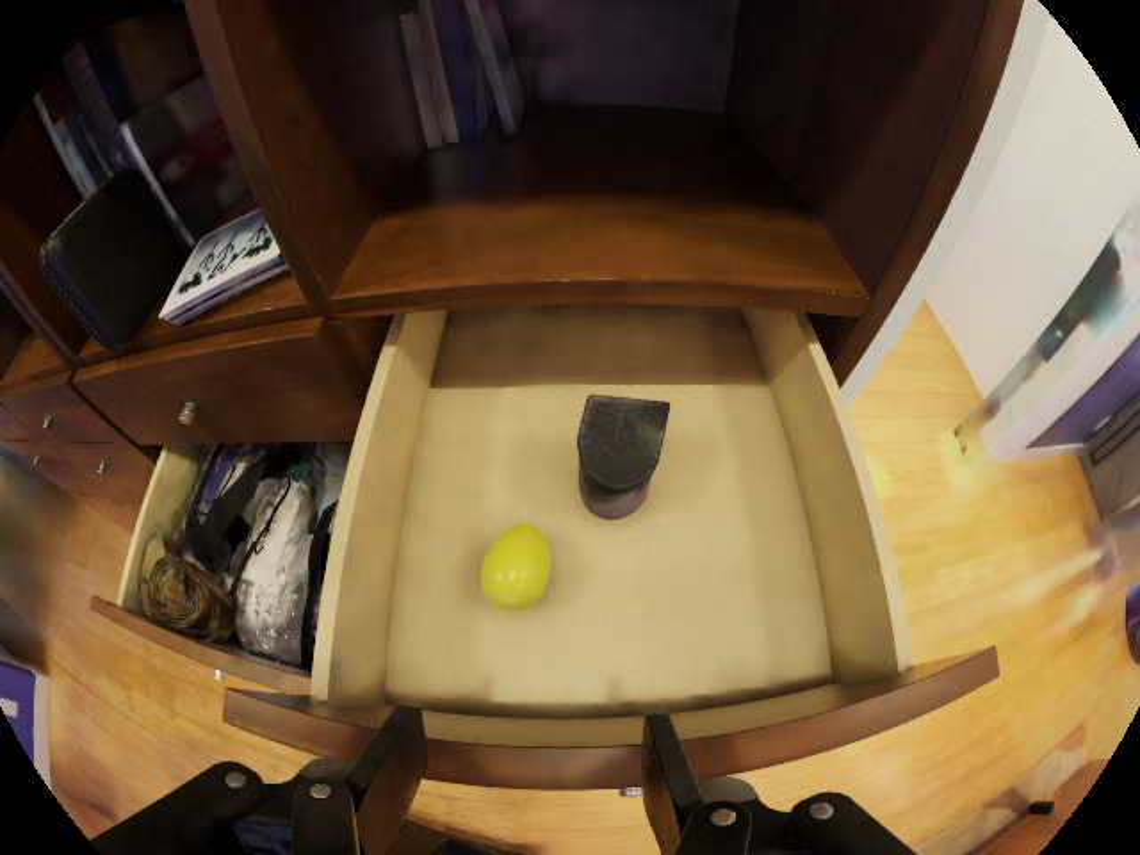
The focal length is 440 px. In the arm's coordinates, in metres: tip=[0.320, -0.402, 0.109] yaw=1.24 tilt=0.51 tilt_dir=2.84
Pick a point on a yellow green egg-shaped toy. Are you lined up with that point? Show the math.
Yellow green egg-shaped toy: at (508, 565)
Spot straight below the gripper: (556, 704)
Offset right in the image ≈ -0.024 m
Offset up in the image ≈ 0.076 m
Image right, in the arm's axes = (cos(yaw), sin(yaw)) = (cos(1.24), sin(1.24)) = (0.325, 0.946)
Image up, in the arm's axes = (-sin(yaw), cos(yaw)) = (-0.946, 0.325)
Move = offset right · image right + offset up · image up = -0.024 · (0.325, 0.946) + 0.076 · (-0.946, 0.325) = (-0.080, 0.002) m
Goal = tip + move = (0.320, -0.402) + (-0.080, 0.002) = (0.240, -0.400) m
Length of the move = √((-0.080)² + 0.002²) = 0.080 m
Lined up (within 0.02 m)? 0.080 ≥ 0.02, so no
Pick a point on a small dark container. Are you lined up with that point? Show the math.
Small dark container: at (611, 476)
Spot straight below the gripper: (556, 704)
Offset right in the image ≈ 0.032 m
Offset up in the image ≈ 0.123 m
Image right, in the arm's axes = (cos(yaw), sin(yaw)) = (cos(1.24), sin(1.24)) = (0.325, 0.946)
Image up, in the arm's axes = (-sin(yaw), cos(yaw)) = (-0.946, 0.325)
Move = offset right · image right + offset up · image up = 0.032 · (0.325, 0.946) + 0.123 · (-0.946, 0.325) = (-0.106, 0.070) m
Goal = tip + move = (0.320, -0.402) + (-0.106, 0.070) = (0.214, -0.332) m
Length of the move = √((-0.106)² + 0.070²) = 0.127 m
Lined up (within 0.02 m)? 0.127 ≥ 0.02, so no
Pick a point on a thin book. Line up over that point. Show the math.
Thin book: at (236, 259)
Spot straight below the gripper: (556, 704)
Offset right in the image ≈ -0.224 m
Offset up in the image ≈ 0.241 m
Image right, in the arm's axes = (cos(yaw), sin(yaw)) = (cos(1.24), sin(1.24)) = (0.325, 0.946)
Image up, in the arm's axes = (-sin(yaw), cos(yaw)) = (-0.946, 0.325)
Move = offset right · image right + offset up · image up = -0.224 · (0.325, 0.946) + 0.241 · (-0.946, 0.325) = (-0.301, -0.134) m
Goal = tip + move = (0.320, -0.402) + (-0.301, -0.134) = (0.019, -0.536) m
Length of the move = √((-0.301)² + (-0.134)²) = 0.329 m
Lined up already (within 0.02 m)? 0.329 ≥ 0.02, so no
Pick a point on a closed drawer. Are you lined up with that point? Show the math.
Closed drawer: at (312, 380)
Spot straight below the gripper: (556, 704)
Offset right in the image ≈ -0.165 m
Offset up in the image ≈ 0.185 m
Image right, in the arm's axes = (cos(yaw), sin(yaw)) = (cos(1.24), sin(1.24)) = (0.325, 0.946)
Image up, in the arm's axes = (-sin(yaw), cos(yaw)) = (-0.946, 0.325)
Move = offset right · image right + offset up · image up = -0.165 · (0.325, 0.946) + 0.185 · (-0.946, 0.325) = (-0.229, -0.096) m
Goal = tip + move = (0.320, -0.402) + (-0.229, -0.096) = (0.091, -0.498) m
Length of the move = √((-0.229)² + (-0.096)²) = 0.248 m
Lined up (within 0.02 m)? 0.248 ≥ 0.02, so no
